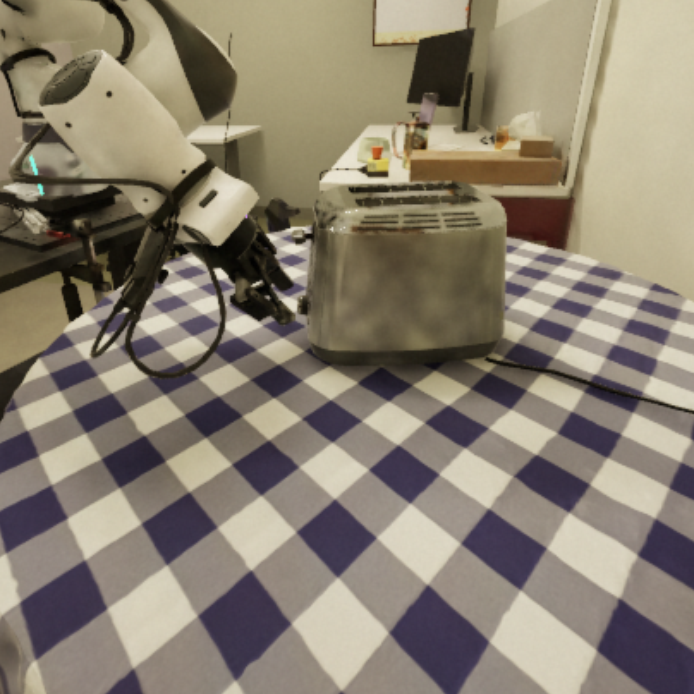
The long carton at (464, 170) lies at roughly 127.4 cm from the camera.
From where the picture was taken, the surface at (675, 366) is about 55.4 cm away.
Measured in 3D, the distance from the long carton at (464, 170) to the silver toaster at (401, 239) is 99.1 cm.
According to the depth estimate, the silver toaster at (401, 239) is 44.4 cm from the camera.
